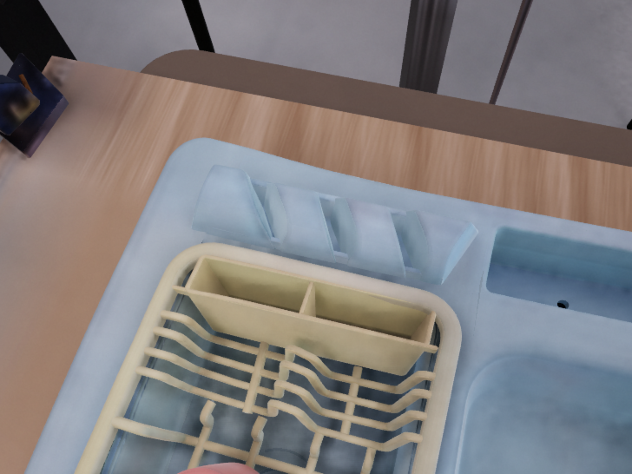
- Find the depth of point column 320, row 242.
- In this image, the depth of point column 320, row 242 is roughly 232 mm.
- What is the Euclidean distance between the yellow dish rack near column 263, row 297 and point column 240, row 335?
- A string stretched from the yellow dish rack near column 263, row 297 to point column 240, row 335 would measure 22 mm.
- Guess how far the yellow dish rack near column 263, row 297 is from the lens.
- The estimated depth of the yellow dish rack near column 263, row 297 from the camera is 265 mm.
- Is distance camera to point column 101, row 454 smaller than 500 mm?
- Yes
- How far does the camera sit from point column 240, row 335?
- Measured from the camera, point column 240, row 335 is 262 mm away.
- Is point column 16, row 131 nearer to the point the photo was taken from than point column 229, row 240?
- No
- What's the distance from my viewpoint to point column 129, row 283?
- The camera is separated from point column 129, row 283 by 245 mm.
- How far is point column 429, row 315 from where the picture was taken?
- The distance from the camera to point column 429, row 315 is 225 mm.
